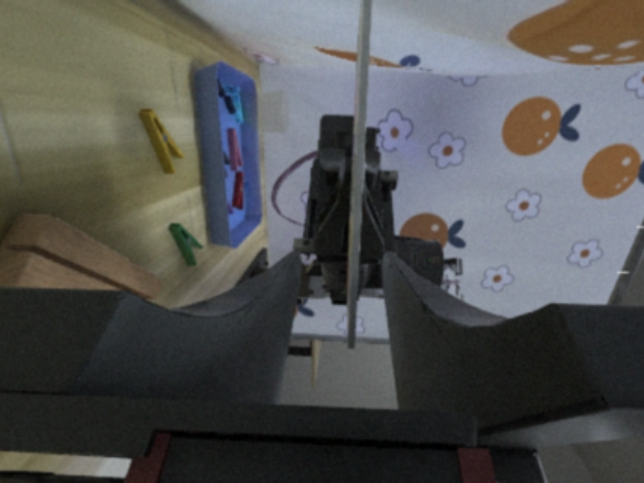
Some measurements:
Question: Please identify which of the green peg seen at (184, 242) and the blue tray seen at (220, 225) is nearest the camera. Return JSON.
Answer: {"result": "green peg"}

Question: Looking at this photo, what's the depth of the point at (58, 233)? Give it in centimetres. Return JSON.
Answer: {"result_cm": 21.3}

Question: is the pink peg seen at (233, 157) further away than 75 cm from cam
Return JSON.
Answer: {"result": false}

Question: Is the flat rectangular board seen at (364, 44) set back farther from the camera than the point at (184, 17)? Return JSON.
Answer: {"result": false}

